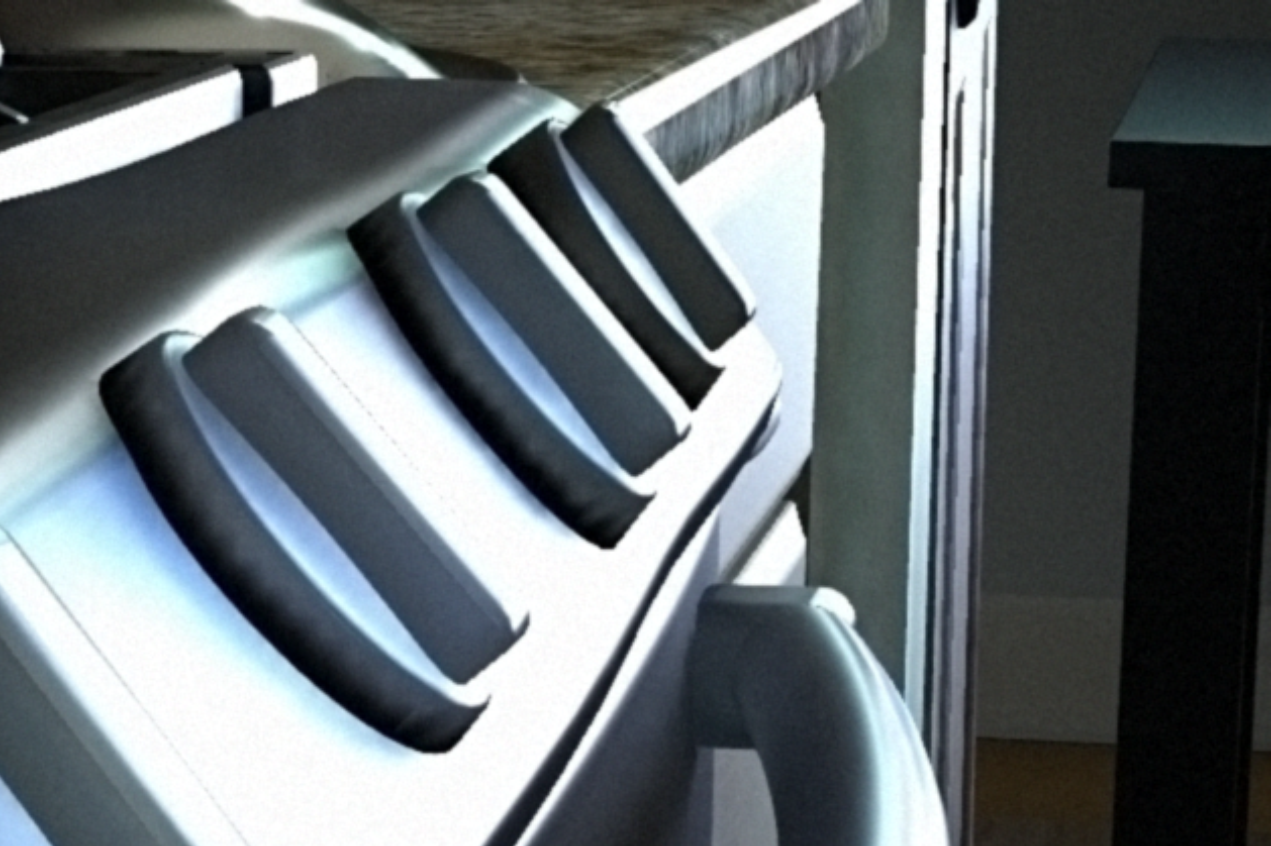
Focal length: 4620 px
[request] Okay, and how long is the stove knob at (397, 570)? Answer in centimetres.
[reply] 5.7
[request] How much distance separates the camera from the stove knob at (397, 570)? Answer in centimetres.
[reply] 52.1
